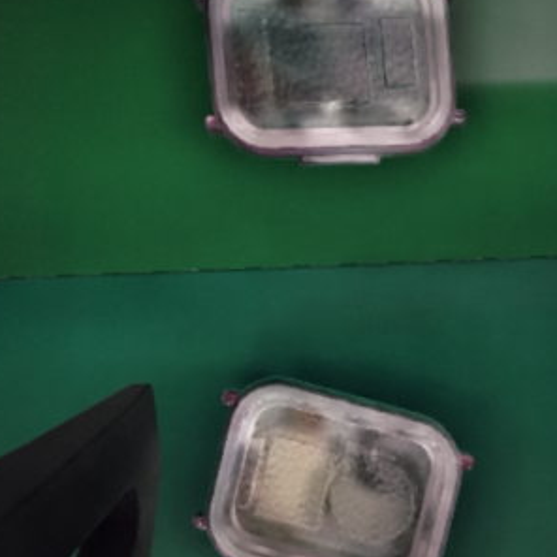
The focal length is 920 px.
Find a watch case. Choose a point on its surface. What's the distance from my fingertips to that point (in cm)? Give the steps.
Where the fingertips would meet: pixel (378, 422), depth ≈ 12.6 cm
Watch case: pixel (309, 495), depth ≈ 18.0 cm
Ahead = object depth - fingertip depth = 18.0 - 12.6 = 5.4 cm
Right of the fingertips ≈ -1.1 cm
Down from the fingertips ≈ 1.8 cm
Total distance = sqrt(ahead^2 + right^2 + down^2) = sqrt(5.4^2 + (-1.1)^2 + 1.8^2) = 5.8 cm
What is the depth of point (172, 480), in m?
0.185
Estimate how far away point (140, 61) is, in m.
0.186
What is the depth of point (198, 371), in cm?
18.5
